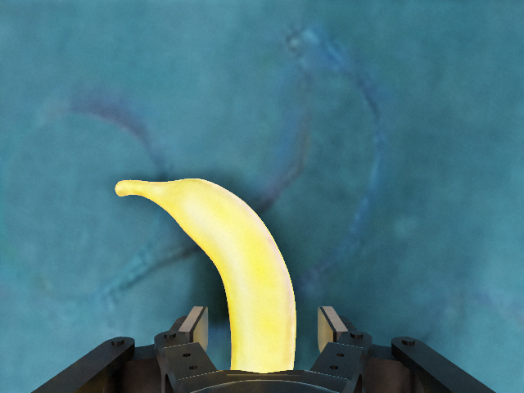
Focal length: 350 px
Measured along the approach axis, the fingertips are short of the point at (491, 374) by 1.9 cm.
To grasp the point at (491, 374), the jaws have to slide right.
The alignment correction needed for the point at (0, 95) in the tool frame is 14.9 cm left and 12.5 cm up.
In gripper coordinates, the offset from the fingertips to the point at (492, 286) is 13.1 cm right, 1.6 cm up and 1.9 cm forward.
